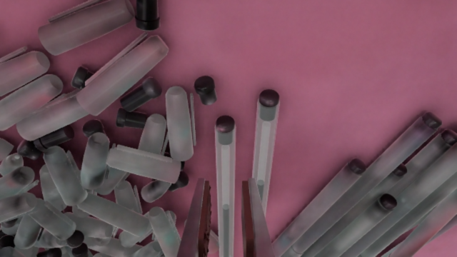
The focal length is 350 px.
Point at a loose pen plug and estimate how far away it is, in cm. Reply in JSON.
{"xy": [141, 93], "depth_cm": 14.0}
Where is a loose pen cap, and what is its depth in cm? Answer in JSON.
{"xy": [138, 63], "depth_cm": 12.6}
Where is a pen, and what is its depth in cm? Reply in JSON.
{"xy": [433, 153], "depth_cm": 17.6}
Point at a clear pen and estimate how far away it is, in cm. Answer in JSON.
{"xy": [226, 153], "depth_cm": 16.2}
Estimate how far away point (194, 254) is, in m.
0.121
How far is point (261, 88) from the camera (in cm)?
15.1
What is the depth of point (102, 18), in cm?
11.6
